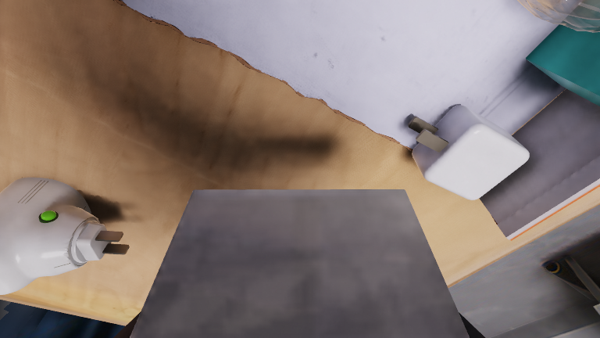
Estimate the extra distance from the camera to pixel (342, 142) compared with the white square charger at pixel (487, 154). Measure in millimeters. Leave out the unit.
26
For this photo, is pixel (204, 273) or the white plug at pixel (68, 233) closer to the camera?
pixel (204, 273)
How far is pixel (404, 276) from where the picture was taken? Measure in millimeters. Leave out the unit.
68
